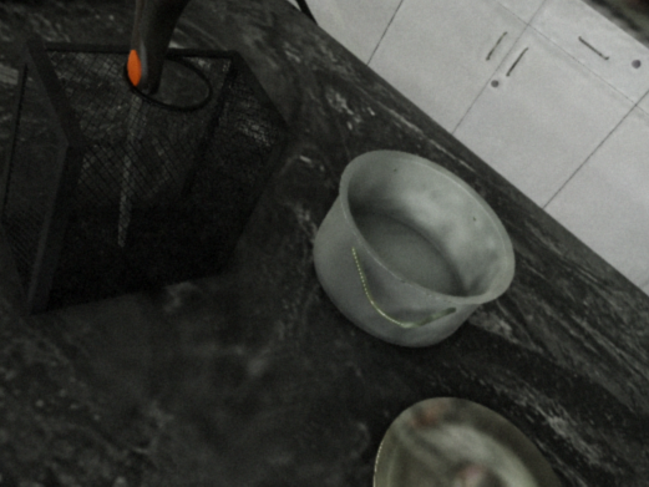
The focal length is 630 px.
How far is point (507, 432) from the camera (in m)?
0.360
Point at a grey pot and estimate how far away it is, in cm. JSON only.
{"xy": [414, 224], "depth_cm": 45.4}
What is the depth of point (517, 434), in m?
0.361
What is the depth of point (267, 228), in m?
0.392
